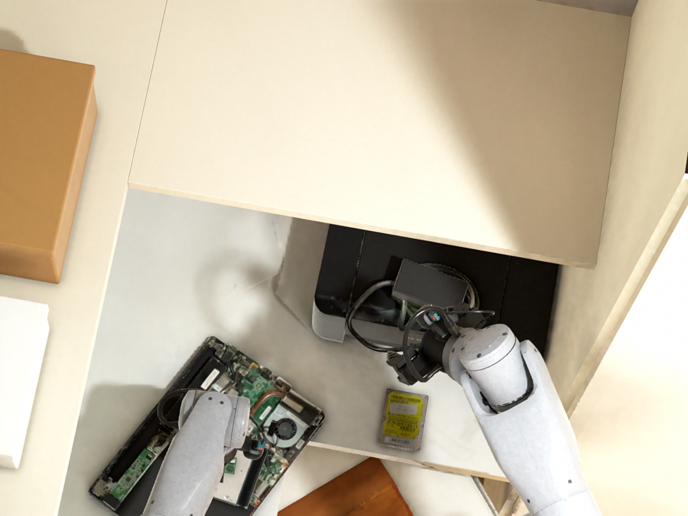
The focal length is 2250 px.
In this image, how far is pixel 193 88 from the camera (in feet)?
10.331

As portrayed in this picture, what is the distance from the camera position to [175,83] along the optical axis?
3150 mm

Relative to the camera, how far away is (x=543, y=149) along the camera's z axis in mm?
3143

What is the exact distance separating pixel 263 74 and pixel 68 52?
0.275 m

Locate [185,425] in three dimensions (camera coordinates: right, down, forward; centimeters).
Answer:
(-23.2, 24.6, 329.5)

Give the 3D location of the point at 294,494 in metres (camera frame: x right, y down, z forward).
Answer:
(-0.082, 0.394, 3.746)

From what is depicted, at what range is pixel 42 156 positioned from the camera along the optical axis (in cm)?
294.4

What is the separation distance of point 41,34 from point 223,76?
264 mm

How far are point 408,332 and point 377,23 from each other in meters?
0.480

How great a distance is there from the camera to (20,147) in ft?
9.666

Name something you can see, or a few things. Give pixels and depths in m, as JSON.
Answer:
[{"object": "hard disk", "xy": [410, 417], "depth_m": 3.691}]

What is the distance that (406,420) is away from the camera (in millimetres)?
3689

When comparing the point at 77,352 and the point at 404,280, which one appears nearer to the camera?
the point at 77,352

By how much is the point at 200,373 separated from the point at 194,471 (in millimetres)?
441

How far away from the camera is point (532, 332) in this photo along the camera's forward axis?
3571 millimetres

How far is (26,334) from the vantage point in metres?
2.923

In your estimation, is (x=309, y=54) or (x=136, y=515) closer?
(x=309, y=54)

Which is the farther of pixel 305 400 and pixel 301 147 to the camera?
pixel 305 400
